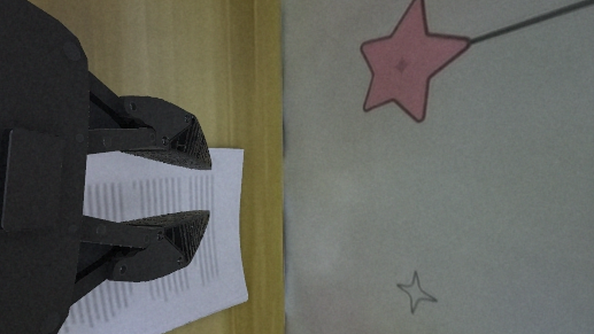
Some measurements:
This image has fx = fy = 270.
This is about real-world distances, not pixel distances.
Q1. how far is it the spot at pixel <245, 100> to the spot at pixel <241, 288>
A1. approx. 26.1 cm

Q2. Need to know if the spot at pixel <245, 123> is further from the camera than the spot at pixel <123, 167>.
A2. yep

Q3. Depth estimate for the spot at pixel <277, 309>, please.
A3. approx. 41.9 cm

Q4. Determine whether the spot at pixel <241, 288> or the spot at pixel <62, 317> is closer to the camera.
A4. the spot at pixel <62, 317>

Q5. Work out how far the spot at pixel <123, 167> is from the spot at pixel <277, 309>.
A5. approx. 30.9 cm

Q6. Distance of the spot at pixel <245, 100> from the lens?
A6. approx. 37.3 cm

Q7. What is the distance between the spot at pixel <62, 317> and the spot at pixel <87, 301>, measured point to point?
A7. approx. 26.2 cm

